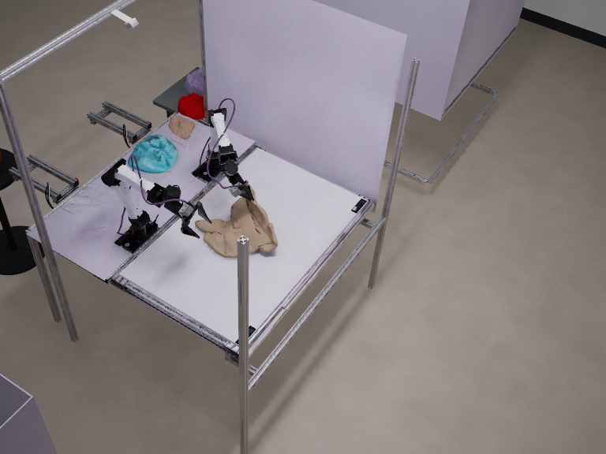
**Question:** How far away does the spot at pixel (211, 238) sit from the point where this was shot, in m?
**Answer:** 3.59

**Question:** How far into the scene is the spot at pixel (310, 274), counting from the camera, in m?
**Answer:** 3.54

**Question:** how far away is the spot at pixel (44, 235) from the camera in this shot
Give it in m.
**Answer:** 3.45

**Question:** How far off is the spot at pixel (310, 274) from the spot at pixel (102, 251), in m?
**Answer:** 1.00

